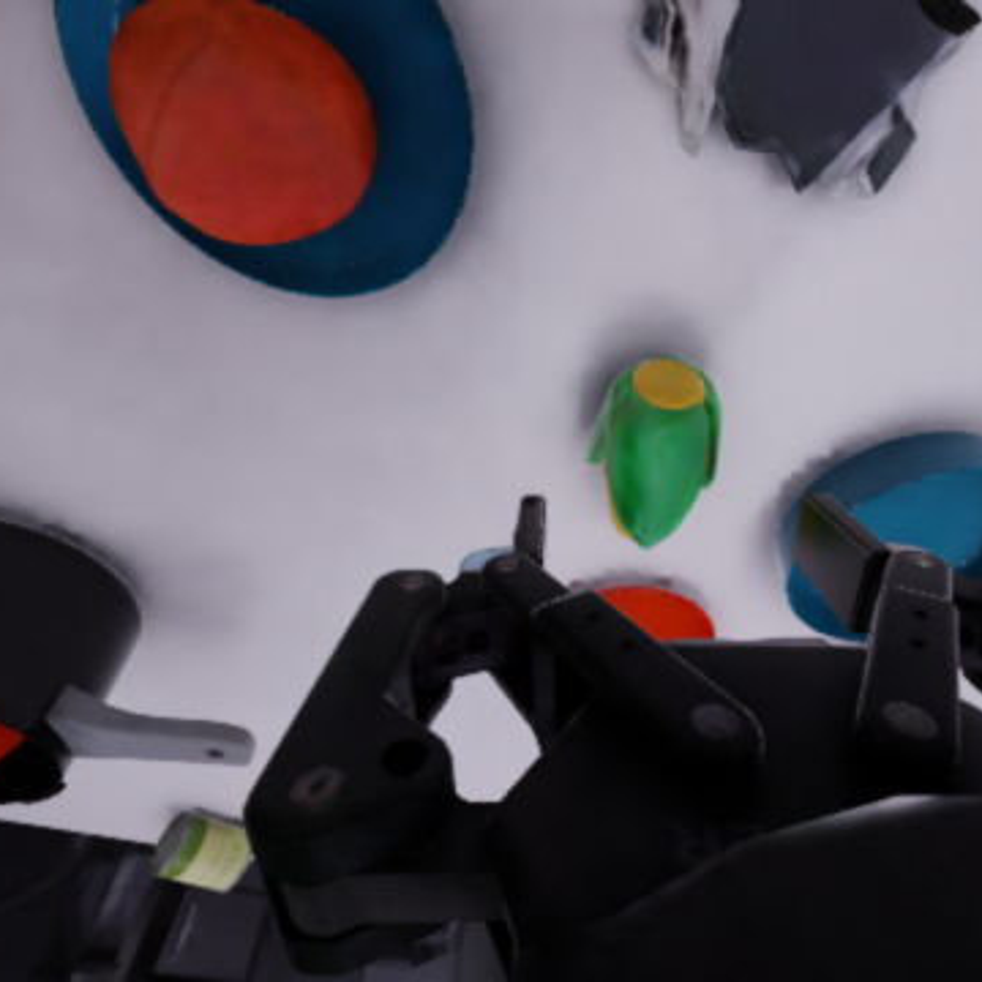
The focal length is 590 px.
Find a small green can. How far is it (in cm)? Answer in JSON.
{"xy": [203, 838], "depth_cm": 46.7}
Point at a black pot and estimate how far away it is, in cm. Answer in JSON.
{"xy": [17, 650], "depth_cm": 22.9}
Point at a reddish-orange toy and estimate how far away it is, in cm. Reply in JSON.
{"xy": [252, 145], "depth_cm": 12.4}
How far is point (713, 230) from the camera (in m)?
0.18
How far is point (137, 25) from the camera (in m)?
0.12
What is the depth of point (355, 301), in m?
0.20
